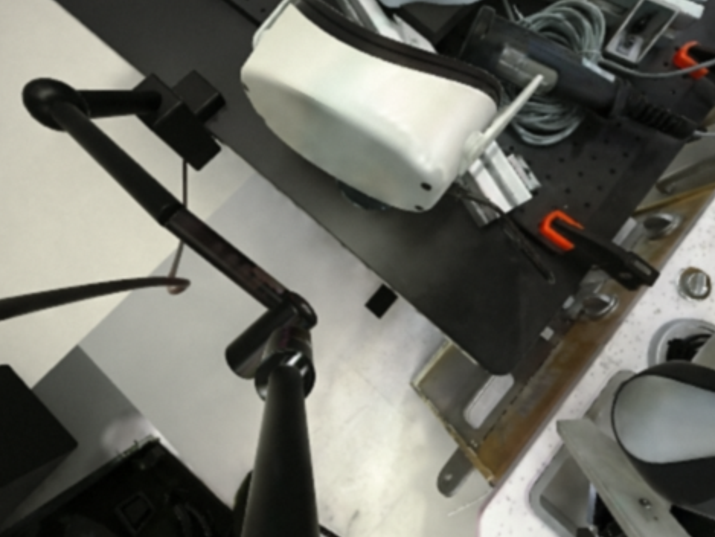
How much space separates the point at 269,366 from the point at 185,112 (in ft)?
0.99

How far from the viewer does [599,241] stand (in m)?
0.29

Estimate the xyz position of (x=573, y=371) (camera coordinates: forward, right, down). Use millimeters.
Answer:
(478, 338, 163)

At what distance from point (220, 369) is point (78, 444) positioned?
0.50 metres

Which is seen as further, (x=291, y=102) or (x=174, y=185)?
(x=174, y=185)

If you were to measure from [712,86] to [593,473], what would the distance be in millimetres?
467

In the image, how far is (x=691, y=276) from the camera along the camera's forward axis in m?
0.47

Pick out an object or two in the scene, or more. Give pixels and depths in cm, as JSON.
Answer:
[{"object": "white vr headset", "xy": [420, 122], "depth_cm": 17.2}, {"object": "grey cable", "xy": [561, 20], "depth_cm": 32.8}]

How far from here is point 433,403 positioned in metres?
0.77

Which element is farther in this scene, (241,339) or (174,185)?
(174,185)

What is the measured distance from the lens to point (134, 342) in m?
0.97

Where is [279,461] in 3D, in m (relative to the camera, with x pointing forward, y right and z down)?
(0.066, -0.018, 0.043)

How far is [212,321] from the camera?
3.240 feet

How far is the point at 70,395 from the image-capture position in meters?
0.94

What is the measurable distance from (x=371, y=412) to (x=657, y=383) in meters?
0.86

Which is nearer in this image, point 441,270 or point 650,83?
point 441,270

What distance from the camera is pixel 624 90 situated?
11.68 inches

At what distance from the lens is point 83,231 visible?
100.6 cm
